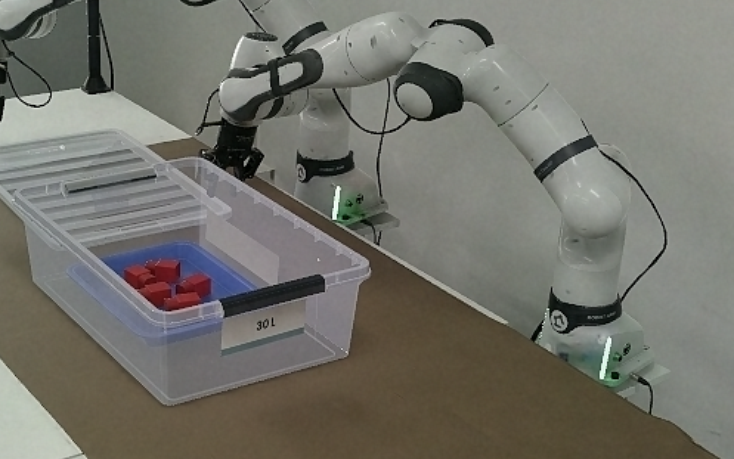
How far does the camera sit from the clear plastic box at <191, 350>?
Approximately 6.7 ft
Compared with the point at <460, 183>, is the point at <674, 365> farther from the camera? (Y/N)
N
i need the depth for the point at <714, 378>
Approximately 9.3 ft
